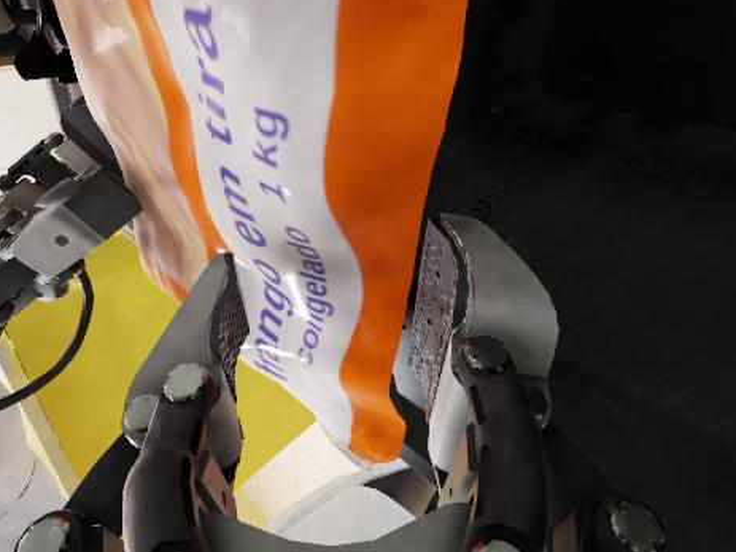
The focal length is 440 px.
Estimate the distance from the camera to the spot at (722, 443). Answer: 157 mm.
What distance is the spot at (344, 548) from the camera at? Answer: 66 mm.
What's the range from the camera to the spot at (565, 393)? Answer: 184 mm.
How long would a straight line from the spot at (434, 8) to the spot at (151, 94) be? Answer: 88 mm.
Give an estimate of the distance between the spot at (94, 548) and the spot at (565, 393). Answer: 165 mm.
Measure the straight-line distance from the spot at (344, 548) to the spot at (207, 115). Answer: 95 mm.
